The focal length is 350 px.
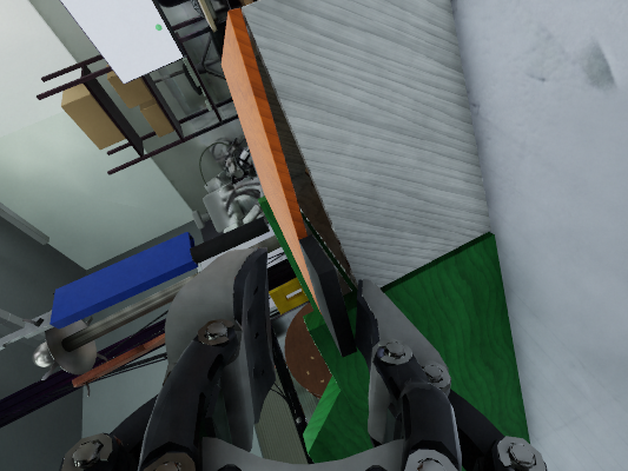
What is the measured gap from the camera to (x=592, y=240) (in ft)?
0.357

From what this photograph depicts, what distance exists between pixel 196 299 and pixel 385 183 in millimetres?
83

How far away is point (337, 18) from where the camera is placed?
0.112 meters

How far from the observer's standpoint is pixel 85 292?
0.420 meters

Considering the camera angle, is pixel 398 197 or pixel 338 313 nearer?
pixel 338 313

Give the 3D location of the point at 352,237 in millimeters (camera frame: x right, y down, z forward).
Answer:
(16, 1, 143)

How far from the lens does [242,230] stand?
41.4 cm

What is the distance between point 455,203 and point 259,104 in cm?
9.0

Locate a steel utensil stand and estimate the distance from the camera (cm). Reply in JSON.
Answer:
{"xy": [66, 350], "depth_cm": 44.9}

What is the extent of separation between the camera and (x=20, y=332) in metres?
0.413

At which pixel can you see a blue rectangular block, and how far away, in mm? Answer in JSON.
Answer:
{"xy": [152, 264], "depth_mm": 421}

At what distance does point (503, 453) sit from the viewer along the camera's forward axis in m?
0.071

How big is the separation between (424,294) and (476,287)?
2.9 cm

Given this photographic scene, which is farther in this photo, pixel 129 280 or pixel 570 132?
pixel 129 280

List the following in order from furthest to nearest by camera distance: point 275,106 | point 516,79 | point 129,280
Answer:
point 129,280 > point 275,106 > point 516,79

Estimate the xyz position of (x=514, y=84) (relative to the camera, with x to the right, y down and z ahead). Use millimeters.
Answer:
(64, -49, 110)

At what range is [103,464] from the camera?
72 millimetres

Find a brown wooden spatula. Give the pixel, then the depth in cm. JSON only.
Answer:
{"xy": [131, 353], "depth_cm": 43.8}

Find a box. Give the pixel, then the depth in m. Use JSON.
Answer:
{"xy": [356, 123], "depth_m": 0.126}

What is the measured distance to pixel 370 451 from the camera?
0.065 meters

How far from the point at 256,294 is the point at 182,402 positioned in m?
0.046
